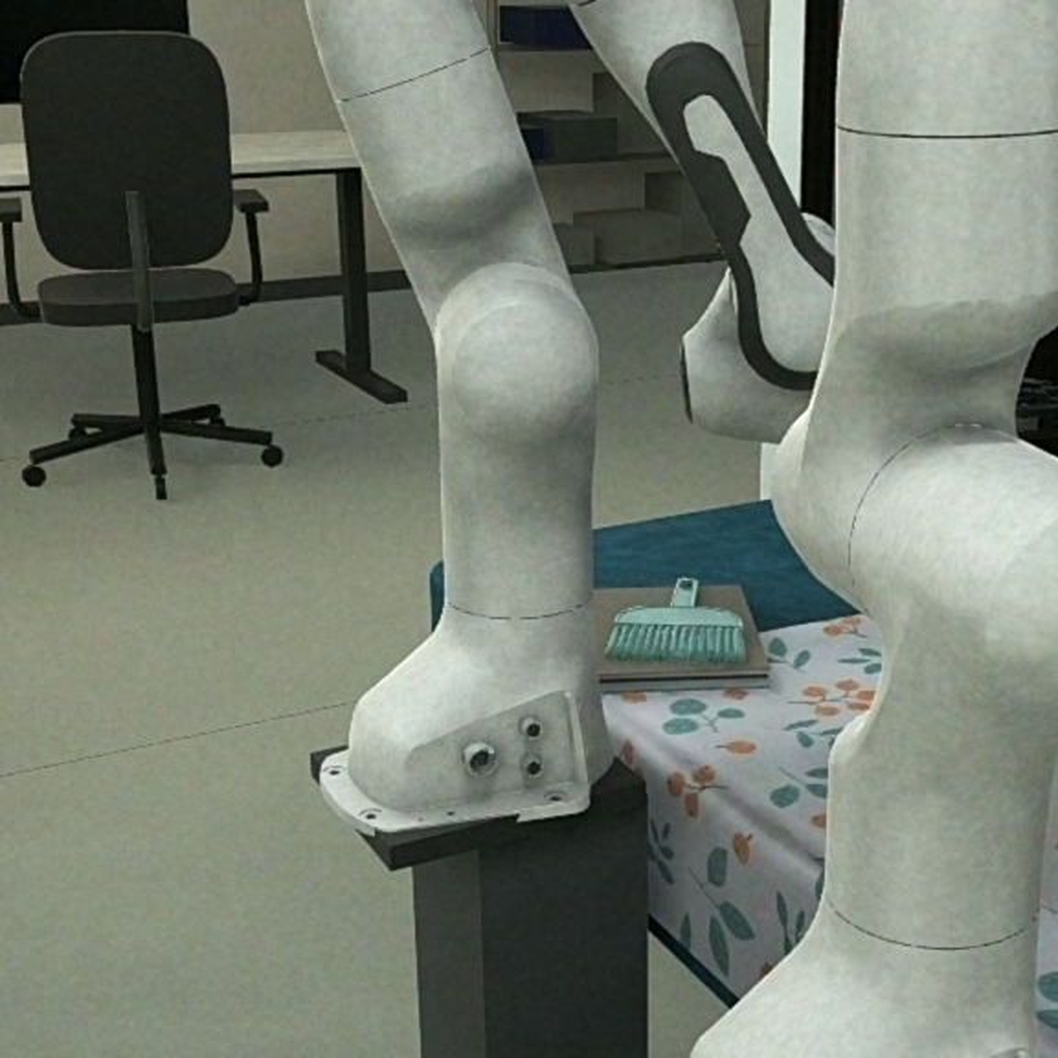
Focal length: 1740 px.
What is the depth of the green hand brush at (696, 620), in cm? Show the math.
Actual span ≈ 11.4 cm
Edges: (615, 620), (741, 620)
Span in the image = 741 - 615 = 126 px
Distance = focal length × actual span / span in the image = 1740 × 11.4 / 126 = 157.4 cm
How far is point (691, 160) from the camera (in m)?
1.200
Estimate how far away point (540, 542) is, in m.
1.237
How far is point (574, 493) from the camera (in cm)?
123.8
